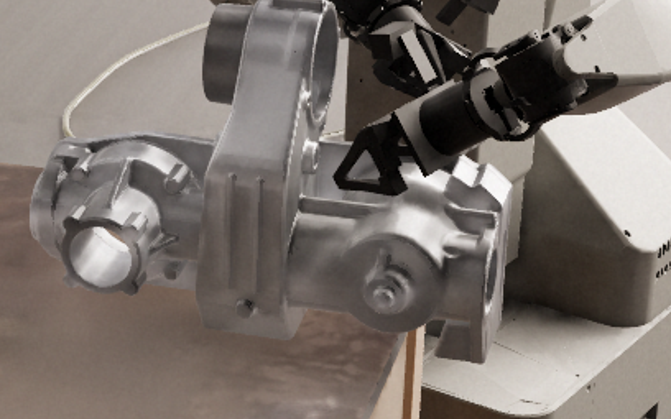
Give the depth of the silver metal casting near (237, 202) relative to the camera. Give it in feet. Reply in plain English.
7.8 ft from the camera.
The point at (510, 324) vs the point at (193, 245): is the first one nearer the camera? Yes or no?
No
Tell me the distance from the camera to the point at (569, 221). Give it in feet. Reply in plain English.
The point at (569, 221) sits about 10.1 ft away.
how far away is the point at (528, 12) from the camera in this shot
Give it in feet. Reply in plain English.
9.6 ft.
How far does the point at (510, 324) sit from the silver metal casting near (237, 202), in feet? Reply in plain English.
Straight line: 2.6 ft.
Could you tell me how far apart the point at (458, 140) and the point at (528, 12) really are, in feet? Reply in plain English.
~2.4 ft
